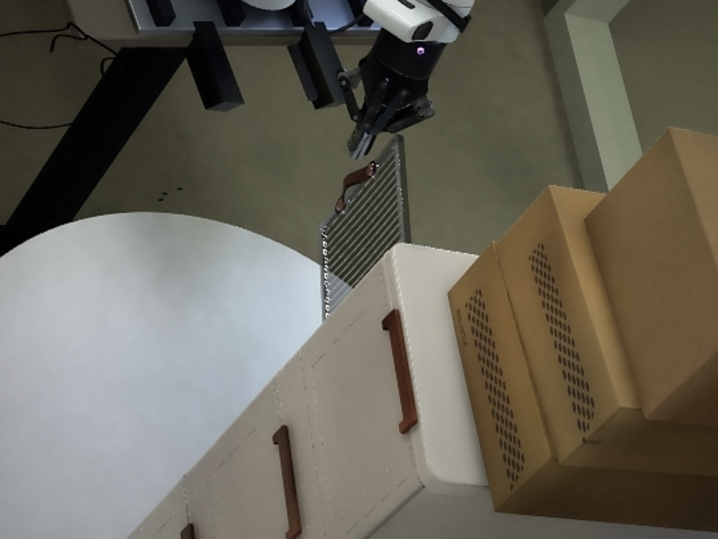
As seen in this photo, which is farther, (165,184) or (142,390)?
(165,184)

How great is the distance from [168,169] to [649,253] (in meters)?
2.338

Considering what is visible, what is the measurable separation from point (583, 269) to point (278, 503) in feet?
1.762

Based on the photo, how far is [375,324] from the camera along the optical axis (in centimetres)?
221.5

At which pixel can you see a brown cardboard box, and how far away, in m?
(614,429), 1.961 m

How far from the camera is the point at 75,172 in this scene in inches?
140.23

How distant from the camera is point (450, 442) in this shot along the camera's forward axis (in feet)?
6.905

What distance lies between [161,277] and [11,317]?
0.265 meters

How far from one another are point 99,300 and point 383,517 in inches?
39.21

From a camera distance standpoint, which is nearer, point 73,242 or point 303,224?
point 73,242

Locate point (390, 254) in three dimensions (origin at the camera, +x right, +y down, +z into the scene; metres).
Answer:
(0.034, -0.016, 2.210)

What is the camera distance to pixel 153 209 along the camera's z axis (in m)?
4.118

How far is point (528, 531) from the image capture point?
7.260 ft

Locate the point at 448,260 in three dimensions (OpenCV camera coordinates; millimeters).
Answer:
(99, -10, 2243)

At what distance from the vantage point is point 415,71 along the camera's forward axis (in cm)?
226.6

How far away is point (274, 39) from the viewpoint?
122.15 inches

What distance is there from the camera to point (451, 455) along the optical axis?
6.877 ft

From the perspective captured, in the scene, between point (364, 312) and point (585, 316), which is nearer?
point (585, 316)
